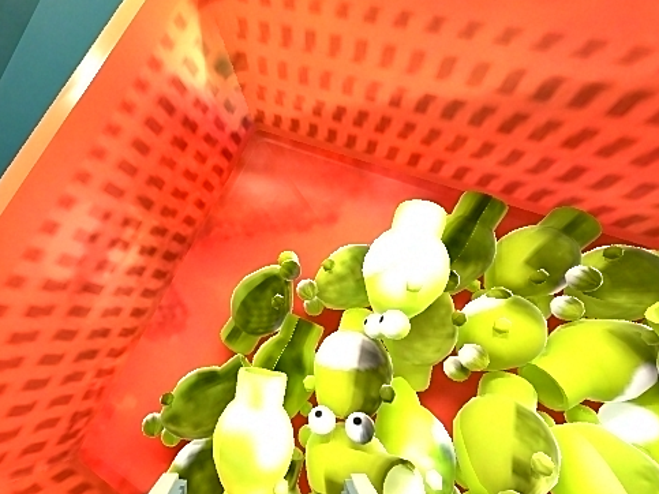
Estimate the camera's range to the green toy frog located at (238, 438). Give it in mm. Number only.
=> 103
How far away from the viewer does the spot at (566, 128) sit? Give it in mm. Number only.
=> 144
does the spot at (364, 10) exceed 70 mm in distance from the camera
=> Yes.
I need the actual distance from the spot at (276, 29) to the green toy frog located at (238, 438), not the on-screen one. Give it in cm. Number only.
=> 17.6
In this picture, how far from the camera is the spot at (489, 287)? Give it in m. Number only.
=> 0.162
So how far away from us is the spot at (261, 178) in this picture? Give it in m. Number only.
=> 0.194
